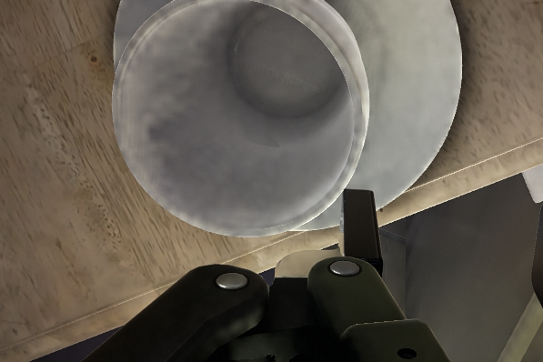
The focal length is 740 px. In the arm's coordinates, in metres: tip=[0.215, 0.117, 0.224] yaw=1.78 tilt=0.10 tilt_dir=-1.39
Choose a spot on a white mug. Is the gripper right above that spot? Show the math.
White mug: at (241, 152)
Going straight down, the gripper lands at: (434, 58)
Error right in the picture: about -0.085 m
Error up in the picture: about -0.044 m
Picture right, in the arm's axes = (cos(yaw), sin(yaw)) = (cos(1.78), sin(1.78)) = (-0.208, 0.978)
Picture up, in the arm's axes = (-sin(yaw), cos(yaw)) = (-0.978, -0.208)
Move = error right * picture right + error up * picture up = -0.085 * (-0.208, 0.978) + (-0.044) * (-0.978, -0.208) = (0.061, -0.074) m
Goal = tip + move = (0.215, 0.117) + (0.061, -0.074) = (0.276, 0.043) m
Distance to move = sqrt(0.061^2 + (-0.074)^2) = 0.096 m
Lined up (within 0.02 m)? 0.096 >= 0.02, so no
